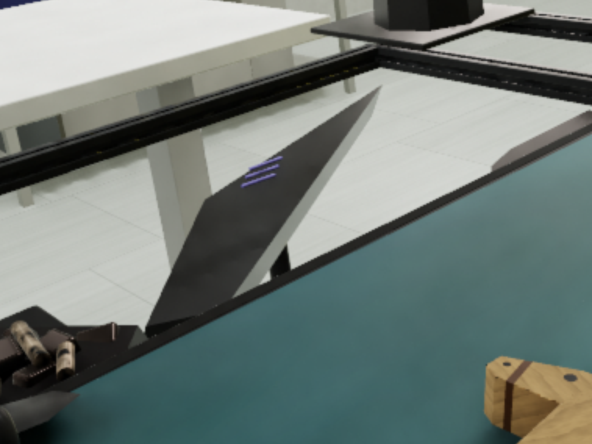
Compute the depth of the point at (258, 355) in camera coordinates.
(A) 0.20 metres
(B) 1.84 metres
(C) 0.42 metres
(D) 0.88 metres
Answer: C
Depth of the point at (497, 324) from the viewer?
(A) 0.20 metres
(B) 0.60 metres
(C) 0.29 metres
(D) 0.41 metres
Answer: D
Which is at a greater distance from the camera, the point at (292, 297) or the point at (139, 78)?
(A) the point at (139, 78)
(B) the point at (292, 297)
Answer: A
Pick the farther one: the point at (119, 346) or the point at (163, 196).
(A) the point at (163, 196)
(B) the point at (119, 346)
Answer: A
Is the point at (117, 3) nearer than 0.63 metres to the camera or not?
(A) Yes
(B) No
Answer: B
